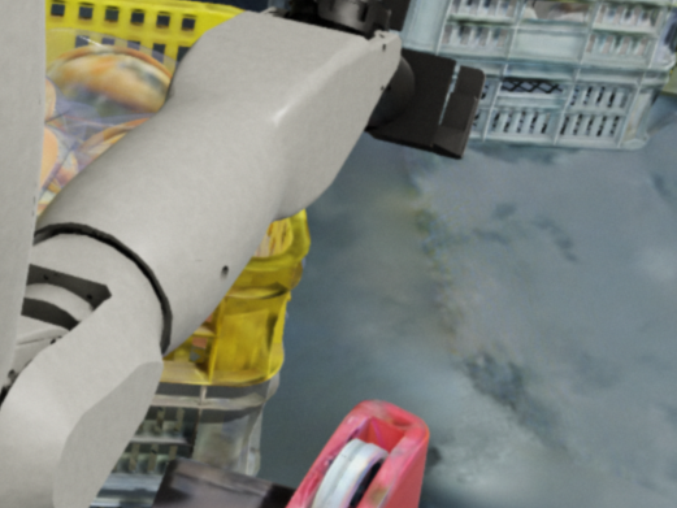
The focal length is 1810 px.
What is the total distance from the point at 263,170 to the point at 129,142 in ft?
0.26

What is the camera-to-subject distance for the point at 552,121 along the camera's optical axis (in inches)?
98.50

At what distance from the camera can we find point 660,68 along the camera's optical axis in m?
2.46

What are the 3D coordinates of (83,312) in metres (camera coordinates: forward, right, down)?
(0.907, -0.127, 0.029)

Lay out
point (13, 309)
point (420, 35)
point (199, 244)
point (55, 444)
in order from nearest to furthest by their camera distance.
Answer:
point (13, 309) < point (55, 444) < point (199, 244) < point (420, 35)

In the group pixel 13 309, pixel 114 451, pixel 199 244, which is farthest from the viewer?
pixel 199 244

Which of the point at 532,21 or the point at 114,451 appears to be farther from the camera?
the point at 532,21

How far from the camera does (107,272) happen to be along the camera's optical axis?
911mm

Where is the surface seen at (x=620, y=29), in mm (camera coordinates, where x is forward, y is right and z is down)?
(2423, 377, -300)

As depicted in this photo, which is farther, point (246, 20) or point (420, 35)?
point (420, 35)

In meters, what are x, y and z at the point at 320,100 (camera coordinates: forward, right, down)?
(1.078, -0.011, -0.091)

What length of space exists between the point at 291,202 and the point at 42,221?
0.606 ft

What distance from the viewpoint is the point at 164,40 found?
1809 mm

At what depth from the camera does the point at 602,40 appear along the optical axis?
243.0cm

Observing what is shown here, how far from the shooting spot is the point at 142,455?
5.330 ft

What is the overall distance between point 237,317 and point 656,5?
108.2 cm

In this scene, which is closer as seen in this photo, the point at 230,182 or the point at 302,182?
the point at 230,182

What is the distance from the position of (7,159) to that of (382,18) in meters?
0.51

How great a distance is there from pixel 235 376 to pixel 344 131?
48.6 centimetres

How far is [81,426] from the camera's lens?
84.0 centimetres

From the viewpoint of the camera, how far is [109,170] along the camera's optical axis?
96.8 cm

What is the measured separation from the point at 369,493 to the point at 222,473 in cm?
17.0

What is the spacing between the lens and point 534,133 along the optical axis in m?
2.51
